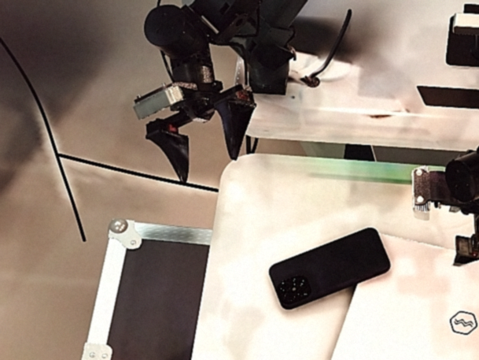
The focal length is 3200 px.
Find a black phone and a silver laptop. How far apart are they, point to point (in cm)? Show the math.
Black phone: at (307, 276), depth ≈ 449.0 cm
Silver laptop: at (420, 335), depth ≈ 443.1 cm
Offset in the image plane ≈ 17.9 cm
Depth offset = 449.0 - 443.1 = 5.9 cm
Straight-line distance = √(offset in the image plane² + depth offset²) = √(17.9² + 5.9²) = 18.8 cm
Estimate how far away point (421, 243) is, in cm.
451.1
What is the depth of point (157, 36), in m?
4.311
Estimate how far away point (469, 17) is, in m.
4.507
